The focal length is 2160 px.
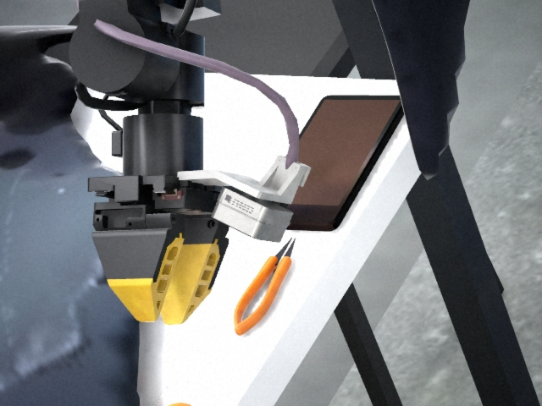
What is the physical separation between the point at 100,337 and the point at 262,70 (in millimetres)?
869

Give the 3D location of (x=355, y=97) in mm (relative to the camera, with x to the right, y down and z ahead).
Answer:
(70, -87, 1781)

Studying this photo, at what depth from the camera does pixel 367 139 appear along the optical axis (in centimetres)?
172.8

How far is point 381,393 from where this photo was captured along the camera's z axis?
258.4 centimetres

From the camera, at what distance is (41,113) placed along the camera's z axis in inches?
74.52

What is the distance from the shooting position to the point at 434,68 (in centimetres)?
149.8

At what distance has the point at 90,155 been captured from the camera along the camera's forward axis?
1.820 metres

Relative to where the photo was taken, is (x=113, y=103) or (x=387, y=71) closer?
(x=113, y=103)

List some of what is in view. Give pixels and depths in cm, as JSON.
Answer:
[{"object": "black garment", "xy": [422, 31], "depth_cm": 148.0}]

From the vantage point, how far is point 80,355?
5.238ft

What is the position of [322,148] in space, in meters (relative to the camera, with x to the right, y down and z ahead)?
(0.041, -0.044, 1.740)

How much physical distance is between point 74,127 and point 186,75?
0.380 m

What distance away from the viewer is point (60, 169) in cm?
182.0

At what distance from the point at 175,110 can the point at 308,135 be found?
0.274 meters

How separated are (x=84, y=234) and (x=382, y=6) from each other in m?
0.386

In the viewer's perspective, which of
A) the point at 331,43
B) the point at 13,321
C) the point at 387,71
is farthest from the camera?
the point at 331,43

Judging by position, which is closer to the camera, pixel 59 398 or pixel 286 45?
pixel 59 398

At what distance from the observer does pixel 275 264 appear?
1.646 meters
